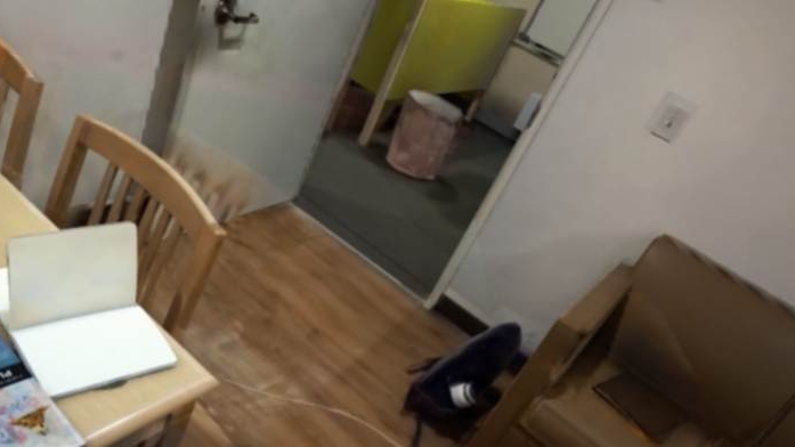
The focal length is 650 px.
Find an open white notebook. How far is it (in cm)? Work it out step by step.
Position in the image: (102, 332)
Edge pixels: (48, 231), (97, 389)
Span in pixels = sqrt((97 - 48)^2 + (389 - 231)^2) = 165 px
Actual span ≈ 24.1 cm
Distance = focal length * actual span / span in pixels = 650 * 24.1 / 165 = 94.9 cm
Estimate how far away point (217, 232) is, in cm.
120.8
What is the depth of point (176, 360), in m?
1.030
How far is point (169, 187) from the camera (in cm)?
130.9
